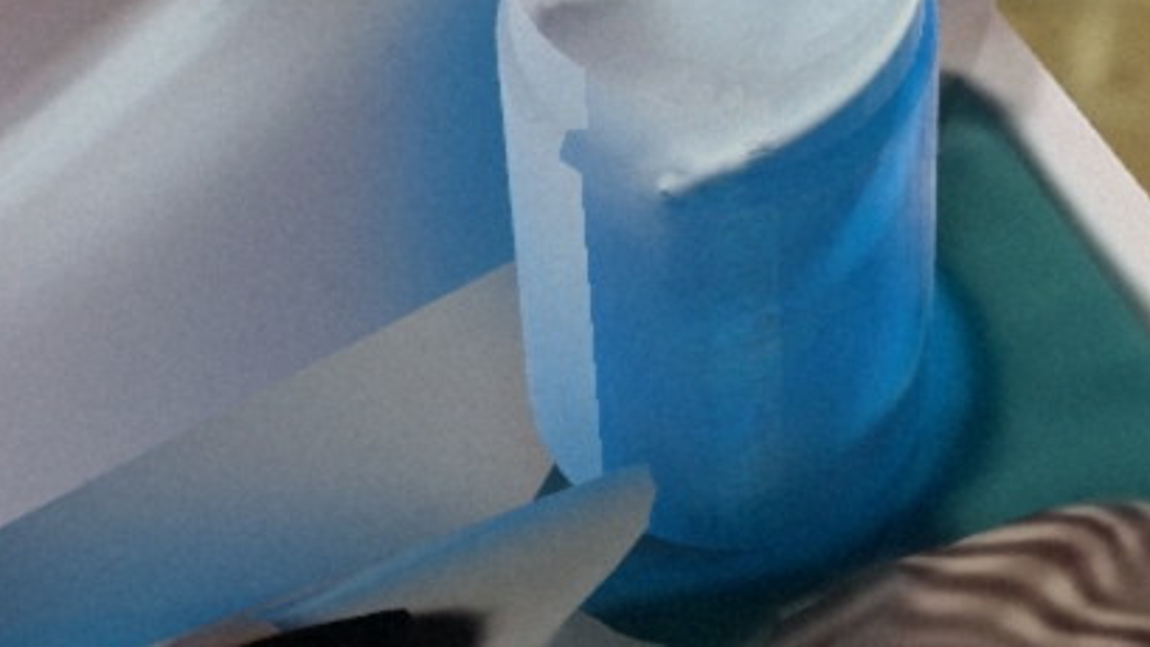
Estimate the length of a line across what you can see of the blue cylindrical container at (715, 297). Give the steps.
Physical size ≈ 8.8 cm
Endpoints: (520, 307), (933, 286)
Apparent size = √((933 - 520)² + (307 - 286)²) = 414 px
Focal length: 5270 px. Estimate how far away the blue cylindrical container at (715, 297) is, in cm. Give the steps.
Distance from the camera = focal length · physical size / apparent size = 5270 · 8.8 / 414 = 112.0 cm
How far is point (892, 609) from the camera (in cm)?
112.1
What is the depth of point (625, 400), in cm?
110.8
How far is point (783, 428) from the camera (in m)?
1.110
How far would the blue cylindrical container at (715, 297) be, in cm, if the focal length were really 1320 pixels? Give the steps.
Distance from the camera = focal length · physical size / apparent size = 1320 · 8.8 / 414 = 28.1 cm
